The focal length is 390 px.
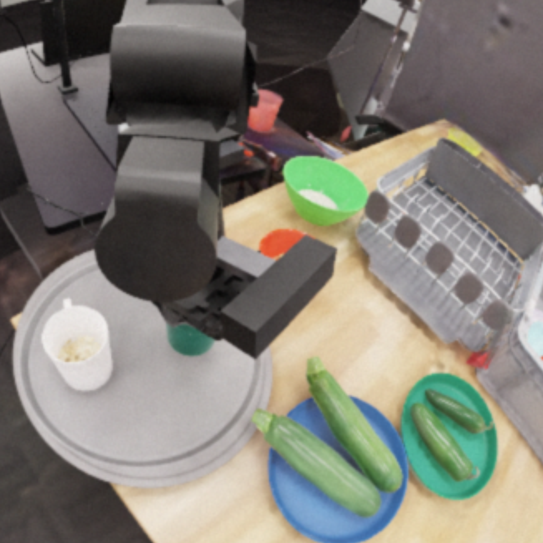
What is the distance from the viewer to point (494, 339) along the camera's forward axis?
2.069 feet

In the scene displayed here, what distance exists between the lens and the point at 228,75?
0.584 feet

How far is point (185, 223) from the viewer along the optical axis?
0.159 m

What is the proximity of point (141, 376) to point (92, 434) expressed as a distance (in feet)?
0.311

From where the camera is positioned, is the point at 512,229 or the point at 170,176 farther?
the point at 512,229

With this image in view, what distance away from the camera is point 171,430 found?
1.310ft

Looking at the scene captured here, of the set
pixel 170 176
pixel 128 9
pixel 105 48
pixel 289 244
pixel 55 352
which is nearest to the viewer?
pixel 170 176

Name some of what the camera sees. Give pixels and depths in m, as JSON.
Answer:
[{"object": "white mug", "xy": [102, 362], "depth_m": 0.375}, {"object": "cutlery caddy", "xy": [497, 193], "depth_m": 0.722}, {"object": "grey dish rack", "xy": [447, 264], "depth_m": 0.539}, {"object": "large green zucchini", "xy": [317, 379], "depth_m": 0.435}, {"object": "bright green bowl", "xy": [329, 171], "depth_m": 0.738}]

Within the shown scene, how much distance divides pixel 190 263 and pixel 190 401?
0.305 m

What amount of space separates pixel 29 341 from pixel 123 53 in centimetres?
40.1

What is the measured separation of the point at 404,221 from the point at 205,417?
15.57 inches

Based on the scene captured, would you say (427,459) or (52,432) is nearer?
(52,432)

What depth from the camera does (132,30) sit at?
0.160 meters

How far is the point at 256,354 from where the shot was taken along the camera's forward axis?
21.7cm

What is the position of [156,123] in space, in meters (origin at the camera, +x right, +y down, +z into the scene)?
(-0.057, -0.082, 0.193)

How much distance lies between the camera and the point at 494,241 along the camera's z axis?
0.783 meters

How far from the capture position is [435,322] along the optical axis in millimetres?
593

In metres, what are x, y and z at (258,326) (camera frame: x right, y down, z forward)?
(-0.007, 0.029, 0.206)
